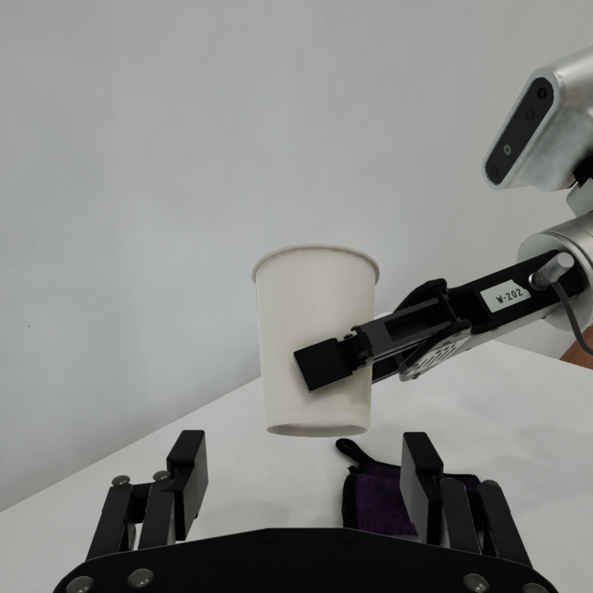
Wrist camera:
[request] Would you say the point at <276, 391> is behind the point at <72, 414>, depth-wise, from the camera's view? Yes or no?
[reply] No
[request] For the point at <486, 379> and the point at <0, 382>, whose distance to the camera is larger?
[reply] point at <486, 379>
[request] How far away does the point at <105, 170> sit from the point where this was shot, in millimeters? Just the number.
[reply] 463
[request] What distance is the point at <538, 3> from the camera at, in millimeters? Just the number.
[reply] 1102
